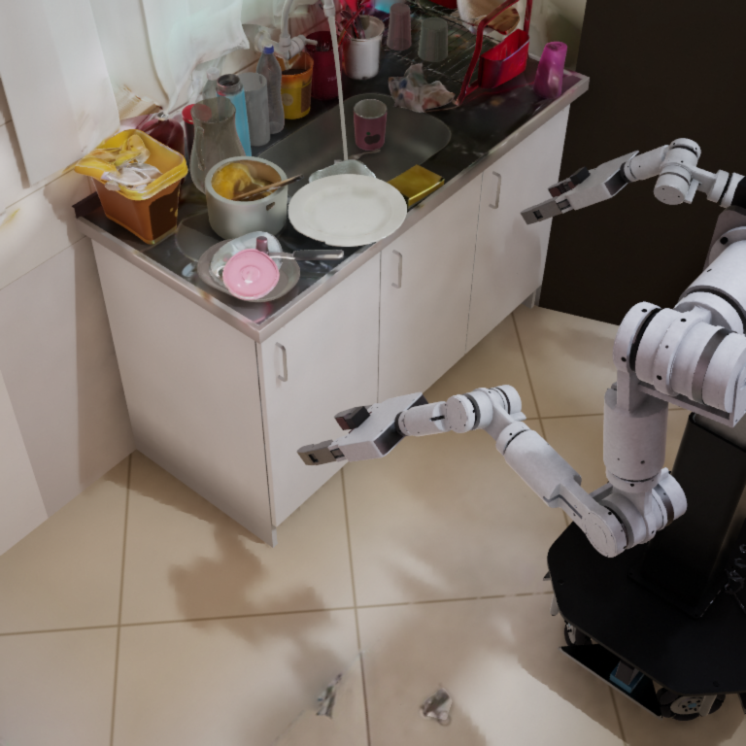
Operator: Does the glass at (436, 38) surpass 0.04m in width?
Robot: yes
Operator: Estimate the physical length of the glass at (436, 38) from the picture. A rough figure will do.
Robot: Looks like 0.1m.
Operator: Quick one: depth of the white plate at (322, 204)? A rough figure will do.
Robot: 2.5m.
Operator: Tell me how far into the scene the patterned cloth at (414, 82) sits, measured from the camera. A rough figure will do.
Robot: It's 2.8m away.
